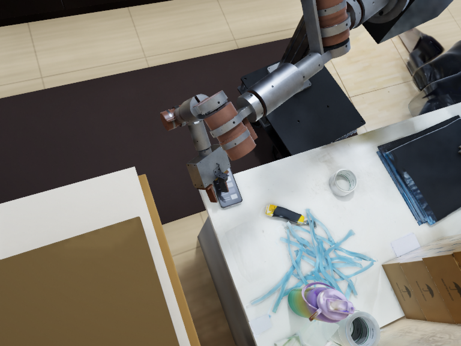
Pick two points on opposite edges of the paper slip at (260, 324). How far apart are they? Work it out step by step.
True size ≈ 5.9 cm
Opposite edges: (253, 328), (270, 320)
Size in the image = √((270 - 253)² + (328 - 320)²) = 19 px
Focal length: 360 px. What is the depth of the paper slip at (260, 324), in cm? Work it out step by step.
Depth = focal length · true size / size in the image = 360 · 5.9 / 19 = 111.8 cm
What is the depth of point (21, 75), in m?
2.011
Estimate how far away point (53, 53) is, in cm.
209.3
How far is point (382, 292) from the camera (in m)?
1.224
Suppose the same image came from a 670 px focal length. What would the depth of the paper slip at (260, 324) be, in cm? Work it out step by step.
Depth = focal length · true size / size in the image = 670 · 5.9 / 19 = 208.1 cm
